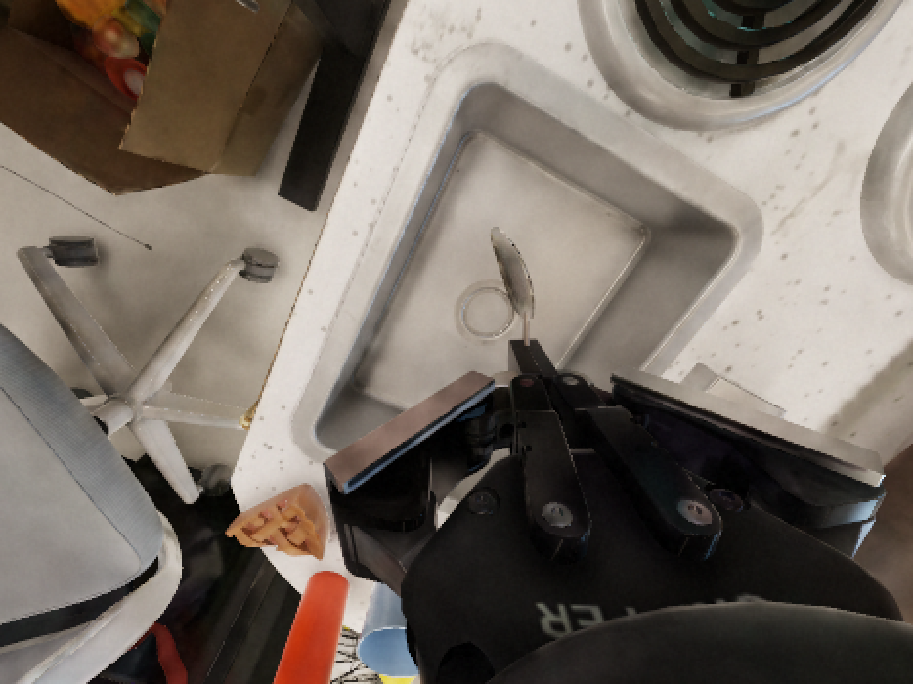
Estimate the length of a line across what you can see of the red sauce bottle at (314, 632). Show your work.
Physical size ≈ 3.3 cm
Edges: (291, 625), (337, 640)
Size in pixels = √((337 − 291)² + (640 − 625)²) = 48 px
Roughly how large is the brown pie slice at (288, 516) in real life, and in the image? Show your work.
Physical size ≈ 5.9 cm
Edges: (248, 508), (330, 526)
Size in pixels = √((330 − 248)² + (526 − 508)²) = 84 px
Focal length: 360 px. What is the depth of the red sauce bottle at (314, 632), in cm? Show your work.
Distance = focal length × physical size / size in pixels = 360 × 3.3 / 48 = 24.8 cm
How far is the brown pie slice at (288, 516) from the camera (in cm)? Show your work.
Distance = focal length × physical size / size in pixels = 360 × 5.9 / 84 = 25.3 cm
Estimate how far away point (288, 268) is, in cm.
76.0
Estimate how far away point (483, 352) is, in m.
0.288
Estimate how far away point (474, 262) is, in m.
0.261
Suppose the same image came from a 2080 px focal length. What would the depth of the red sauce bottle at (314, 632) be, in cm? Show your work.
Distance = focal length × physical size / size in pixels = 2080 × 3.3 / 48 = 143.0 cm
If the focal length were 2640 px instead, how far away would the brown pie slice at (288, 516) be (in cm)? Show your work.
Distance = focal length × physical size / size in pixels = 2640 × 5.9 / 84 = 185.4 cm
